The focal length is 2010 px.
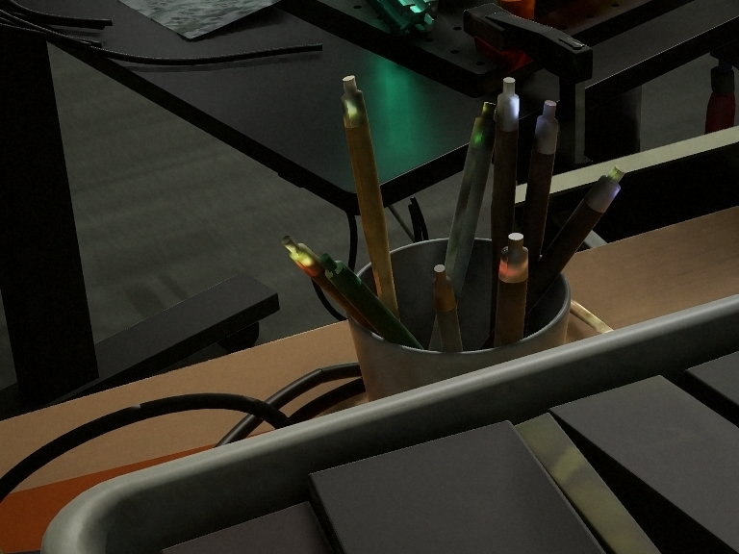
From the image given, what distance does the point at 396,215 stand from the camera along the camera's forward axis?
6.156ft

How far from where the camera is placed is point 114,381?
2.382 m

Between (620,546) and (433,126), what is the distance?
0.831 meters

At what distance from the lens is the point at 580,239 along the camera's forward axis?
0.693 meters

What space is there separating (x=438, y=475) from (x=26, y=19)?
0.994m

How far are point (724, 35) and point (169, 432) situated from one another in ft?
2.354

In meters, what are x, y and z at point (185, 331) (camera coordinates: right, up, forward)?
(-0.225, -0.066, 2.449)

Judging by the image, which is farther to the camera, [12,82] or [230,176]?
[230,176]

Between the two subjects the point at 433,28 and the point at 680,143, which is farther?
the point at 433,28

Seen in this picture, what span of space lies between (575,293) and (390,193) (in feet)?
1.259

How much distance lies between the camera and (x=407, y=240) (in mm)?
2764

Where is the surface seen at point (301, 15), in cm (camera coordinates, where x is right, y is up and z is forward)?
(-4.8, 18.5, 142.0)

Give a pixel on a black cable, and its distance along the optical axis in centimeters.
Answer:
(273,400), 75.9 centimeters

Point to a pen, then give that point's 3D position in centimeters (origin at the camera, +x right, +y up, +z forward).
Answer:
(365, 199), at (-0.2, 2.7, 70.2)

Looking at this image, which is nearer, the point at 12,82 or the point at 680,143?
the point at 680,143

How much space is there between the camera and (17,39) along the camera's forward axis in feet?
6.942

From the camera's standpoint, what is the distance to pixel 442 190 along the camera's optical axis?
113.37 inches

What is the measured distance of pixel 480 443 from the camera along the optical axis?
0.520 m

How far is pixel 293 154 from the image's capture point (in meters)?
1.252
